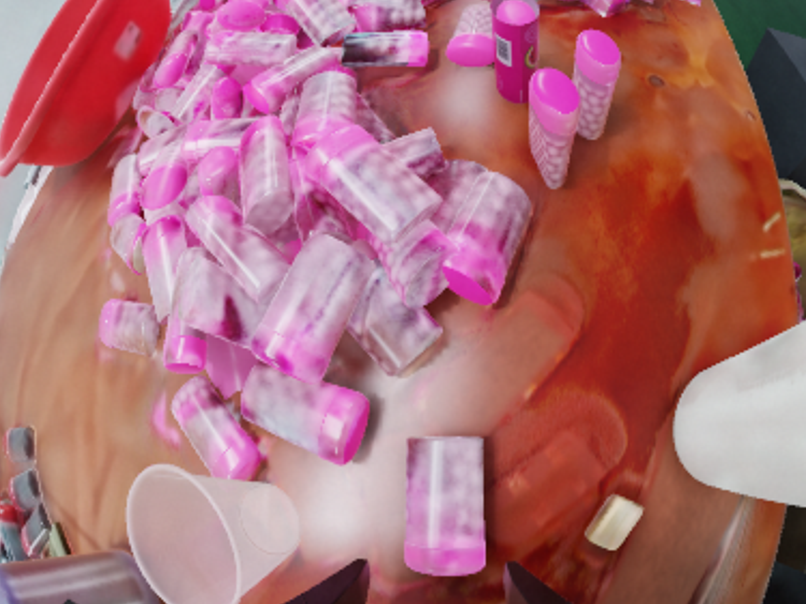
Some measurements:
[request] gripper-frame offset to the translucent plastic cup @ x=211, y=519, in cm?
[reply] left by 12.2, then down by 2.6, then forward by 4.2
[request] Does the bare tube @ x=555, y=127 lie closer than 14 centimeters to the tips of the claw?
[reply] No.
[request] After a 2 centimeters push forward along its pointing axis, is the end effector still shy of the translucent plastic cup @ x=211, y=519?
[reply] Yes.
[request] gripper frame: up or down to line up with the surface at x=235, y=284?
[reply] up
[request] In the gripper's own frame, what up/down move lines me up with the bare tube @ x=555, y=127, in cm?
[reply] up by 17.0
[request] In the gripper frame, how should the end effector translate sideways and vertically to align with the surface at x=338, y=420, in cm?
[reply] left by 4.6, then up by 3.6
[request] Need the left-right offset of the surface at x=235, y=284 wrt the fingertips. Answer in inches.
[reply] left by 3.7
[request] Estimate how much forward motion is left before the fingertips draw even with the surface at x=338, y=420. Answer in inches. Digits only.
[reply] 2.1
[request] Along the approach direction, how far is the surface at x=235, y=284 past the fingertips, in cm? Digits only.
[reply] 5.5
